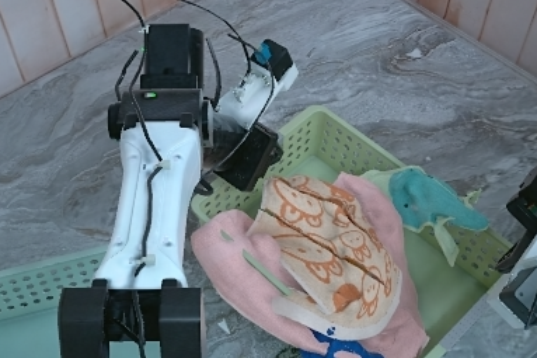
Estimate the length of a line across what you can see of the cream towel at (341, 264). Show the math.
Actual span ≈ 16.4 cm
Edges: (251, 226), (400, 290)
Span in the image = √((400 - 251)² + (290 - 226)²) = 162 px
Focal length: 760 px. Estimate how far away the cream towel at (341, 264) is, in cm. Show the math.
Depth = focal length × actual span / span in the image = 760 × 16.4 / 162 = 76.9 cm
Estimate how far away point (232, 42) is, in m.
1.11
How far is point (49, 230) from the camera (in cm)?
92.9
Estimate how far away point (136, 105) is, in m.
0.61
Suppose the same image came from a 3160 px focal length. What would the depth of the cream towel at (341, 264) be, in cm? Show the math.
Depth = focal length × actual span / span in the image = 3160 × 16.4 / 162 = 319.9 cm
